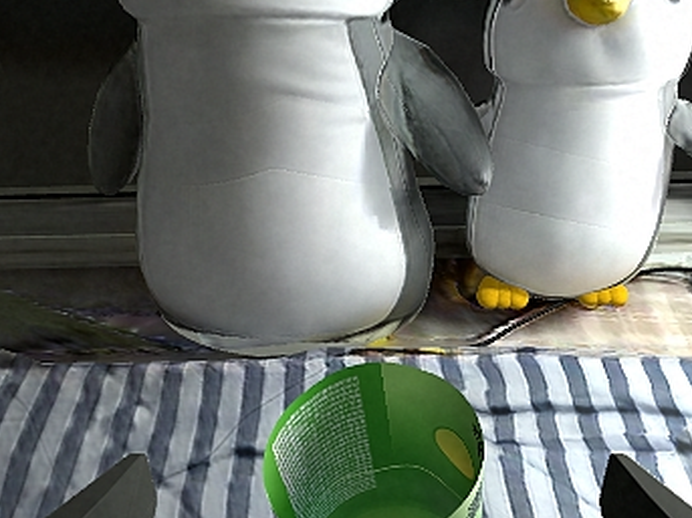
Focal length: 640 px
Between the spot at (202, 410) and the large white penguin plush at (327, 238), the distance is 11.0 centimeters.
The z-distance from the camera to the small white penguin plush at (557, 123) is 34.2 centimeters.
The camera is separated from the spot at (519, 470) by 29.7 centimeters.
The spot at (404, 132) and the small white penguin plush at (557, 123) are 8.9 centimeters apart.
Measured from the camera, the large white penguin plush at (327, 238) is 34.6 centimeters away.
